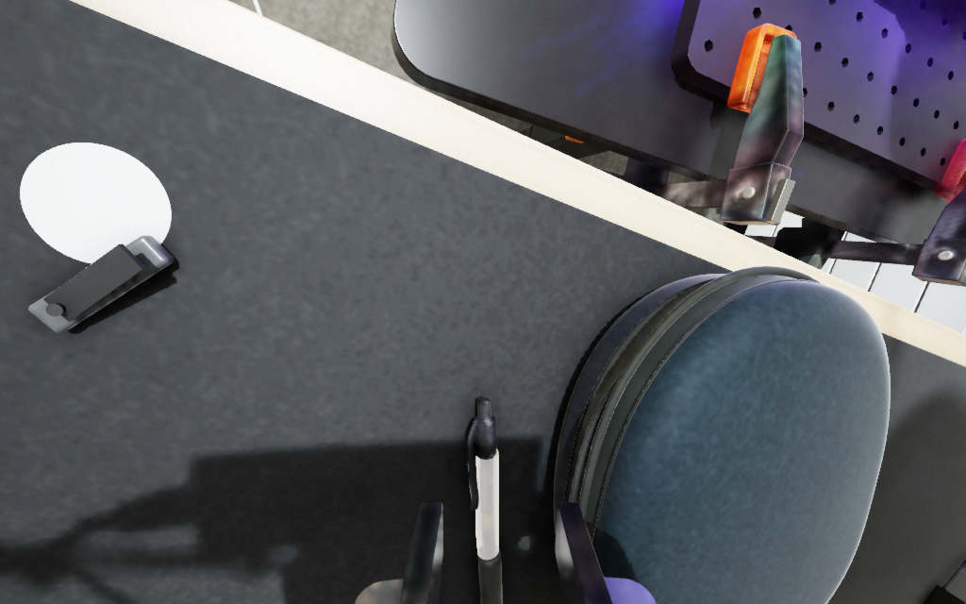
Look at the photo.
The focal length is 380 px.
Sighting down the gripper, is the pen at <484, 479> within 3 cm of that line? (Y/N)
Y.
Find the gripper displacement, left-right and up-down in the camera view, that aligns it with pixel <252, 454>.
9.8 cm left and 1.0 cm up in the tool frame.
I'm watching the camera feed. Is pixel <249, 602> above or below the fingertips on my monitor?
Pixel <249, 602> appears below the fingertips in the 2D image.
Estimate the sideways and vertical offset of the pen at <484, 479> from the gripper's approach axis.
The sideways and vertical offset from the gripper's axis to the pen at <484, 479> is 0.5 cm left and 1.4 cm down.
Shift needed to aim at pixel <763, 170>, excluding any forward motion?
Jog 13.7 cm right and 12.5 cm up.
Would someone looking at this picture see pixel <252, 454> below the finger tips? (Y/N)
N.
